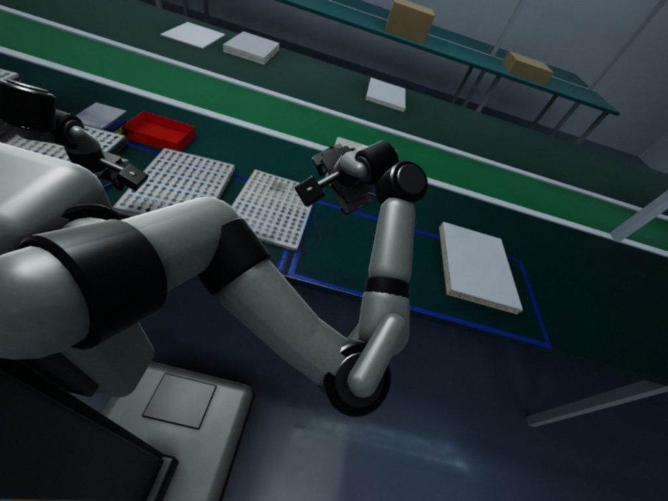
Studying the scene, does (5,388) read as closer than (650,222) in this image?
Yes

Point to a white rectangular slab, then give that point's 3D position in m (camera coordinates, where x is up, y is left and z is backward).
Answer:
(283, 193), at (0.198, 0.175, -1.037)

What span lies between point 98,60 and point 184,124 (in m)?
0.656

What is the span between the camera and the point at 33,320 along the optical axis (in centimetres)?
19.1

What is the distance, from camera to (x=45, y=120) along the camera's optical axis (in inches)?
18.51

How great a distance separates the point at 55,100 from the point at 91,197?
35.2 centimetres

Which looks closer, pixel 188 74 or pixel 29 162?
pixel 29 162

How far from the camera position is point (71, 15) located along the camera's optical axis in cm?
154.5

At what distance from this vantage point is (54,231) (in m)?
0.225

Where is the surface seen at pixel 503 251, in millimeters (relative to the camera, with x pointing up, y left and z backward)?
(-4, -612, -1077)

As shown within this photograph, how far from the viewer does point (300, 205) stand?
100.8cm

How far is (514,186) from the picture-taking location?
1.486m

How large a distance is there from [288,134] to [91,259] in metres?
1.205

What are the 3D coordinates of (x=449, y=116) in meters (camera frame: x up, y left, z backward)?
(0.840, -0.721, -1.873)

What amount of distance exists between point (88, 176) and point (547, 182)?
6.303 ft

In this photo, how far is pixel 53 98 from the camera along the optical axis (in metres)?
0.473

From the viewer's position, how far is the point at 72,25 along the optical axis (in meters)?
1.474

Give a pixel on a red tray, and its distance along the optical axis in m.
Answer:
(178,138), 1.100 m

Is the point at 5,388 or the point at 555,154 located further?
the point at 555,154
